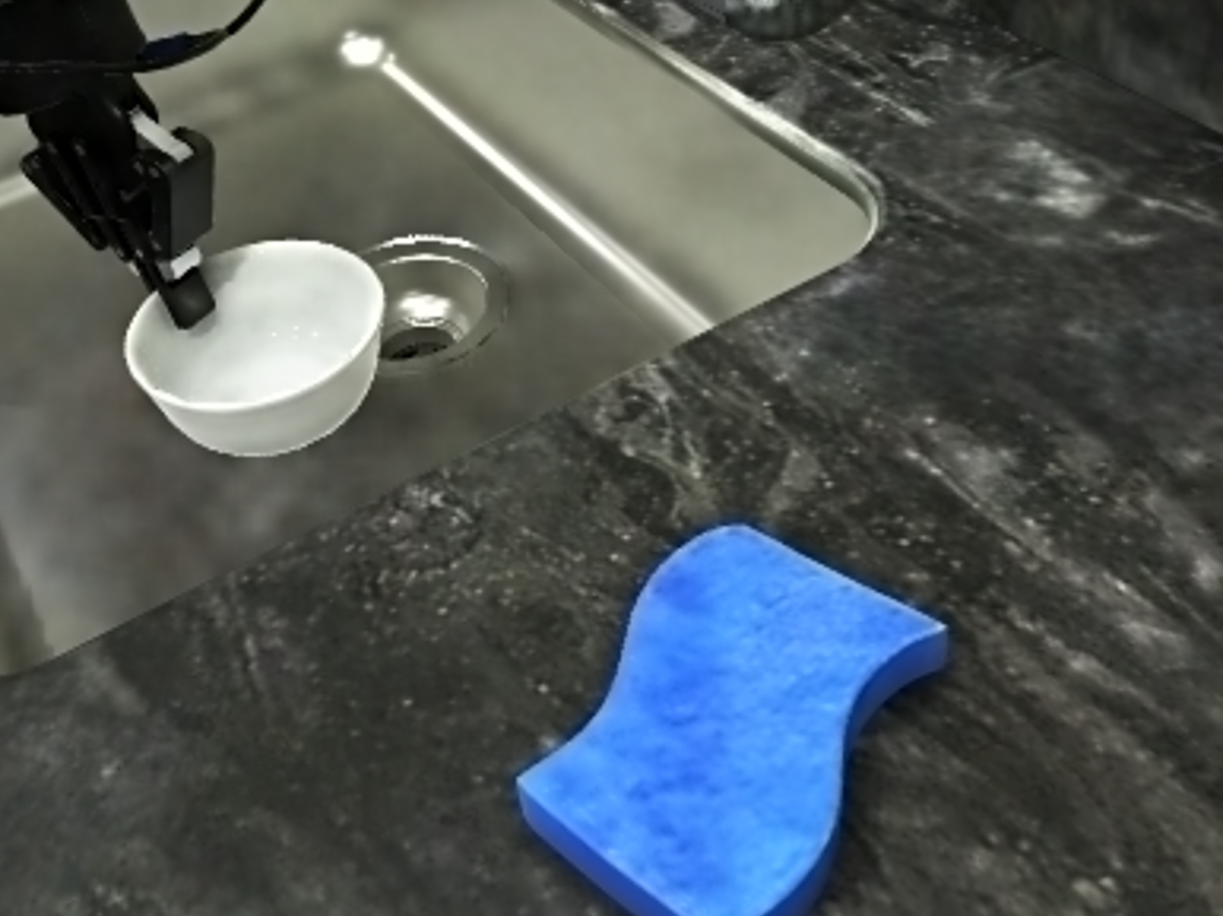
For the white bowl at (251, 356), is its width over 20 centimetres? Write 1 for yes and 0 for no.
0
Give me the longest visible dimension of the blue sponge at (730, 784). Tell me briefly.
10.9 centimetres.
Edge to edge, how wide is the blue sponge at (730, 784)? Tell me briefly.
I'd put it at 6.8 centimetres.
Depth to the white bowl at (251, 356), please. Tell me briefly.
71.1 centimetres, roughly.
